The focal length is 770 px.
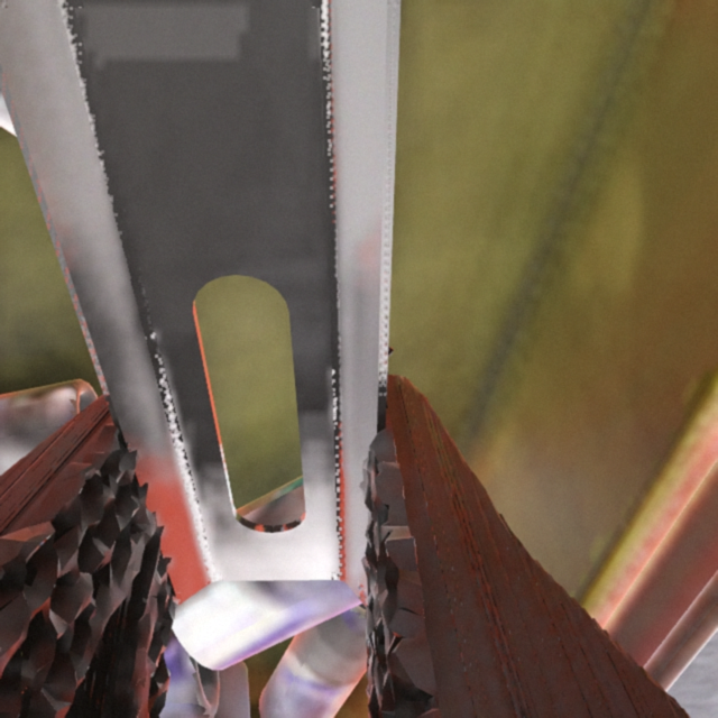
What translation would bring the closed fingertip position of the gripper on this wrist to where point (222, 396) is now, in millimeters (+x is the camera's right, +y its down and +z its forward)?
(-12, 0, 36)

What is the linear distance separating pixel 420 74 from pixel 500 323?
0.137 ft

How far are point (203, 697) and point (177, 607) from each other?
0.024 meters

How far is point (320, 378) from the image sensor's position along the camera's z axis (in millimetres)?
63

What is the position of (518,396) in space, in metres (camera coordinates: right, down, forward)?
(0.025, 0.006, 0.120)

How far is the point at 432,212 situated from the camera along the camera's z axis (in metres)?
0.106

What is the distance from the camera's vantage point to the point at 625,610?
0.091 m

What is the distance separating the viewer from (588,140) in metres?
0.102

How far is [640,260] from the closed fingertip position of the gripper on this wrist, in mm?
47

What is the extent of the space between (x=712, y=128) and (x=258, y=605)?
0.090m

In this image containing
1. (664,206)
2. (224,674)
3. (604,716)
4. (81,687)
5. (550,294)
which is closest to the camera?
(604,716)

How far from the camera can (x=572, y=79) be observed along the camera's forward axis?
0.319 feet

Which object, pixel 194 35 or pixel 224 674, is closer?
pixel 194 35

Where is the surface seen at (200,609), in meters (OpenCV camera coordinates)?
(-0.025, 0.039, 0.120)

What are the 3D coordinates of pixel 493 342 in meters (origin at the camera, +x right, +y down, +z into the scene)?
(0.021, -0.003, 0.122)

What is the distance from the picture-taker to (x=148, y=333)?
5.9 cm

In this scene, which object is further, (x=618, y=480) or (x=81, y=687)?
(x=618, y=480)

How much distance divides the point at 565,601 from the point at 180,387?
3.6cm

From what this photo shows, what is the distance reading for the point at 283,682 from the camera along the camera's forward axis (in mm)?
154

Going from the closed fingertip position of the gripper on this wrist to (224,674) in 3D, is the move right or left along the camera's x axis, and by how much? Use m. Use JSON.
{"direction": "left", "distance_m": 0.018}

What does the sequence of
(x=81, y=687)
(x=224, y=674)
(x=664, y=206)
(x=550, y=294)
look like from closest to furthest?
(x=81, y=687)
(x=664, y=206)
(x=550, y=294)
(x=224, y=674)

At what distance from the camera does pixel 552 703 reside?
35 mm

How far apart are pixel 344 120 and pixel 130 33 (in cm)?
1.3

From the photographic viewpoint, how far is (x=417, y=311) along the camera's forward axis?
0.379ft

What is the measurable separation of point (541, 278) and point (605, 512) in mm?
36

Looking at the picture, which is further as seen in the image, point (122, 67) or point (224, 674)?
point (224, 674)

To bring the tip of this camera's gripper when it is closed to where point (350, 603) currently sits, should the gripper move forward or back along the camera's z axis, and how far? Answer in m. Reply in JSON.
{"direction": "forward", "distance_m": 0.037}
